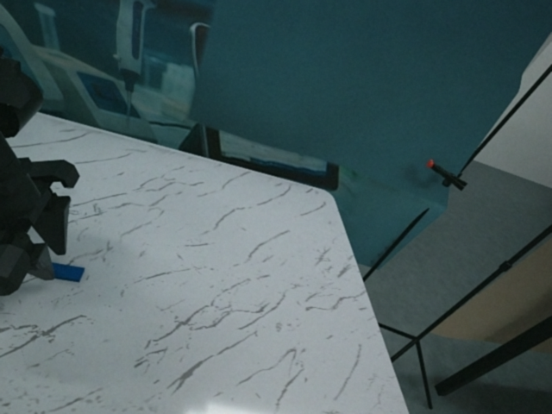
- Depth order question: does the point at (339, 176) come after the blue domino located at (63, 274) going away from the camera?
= Yep.
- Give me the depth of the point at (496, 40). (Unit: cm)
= 72.9
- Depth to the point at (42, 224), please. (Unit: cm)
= 40.5
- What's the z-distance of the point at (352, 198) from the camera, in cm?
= 108.9
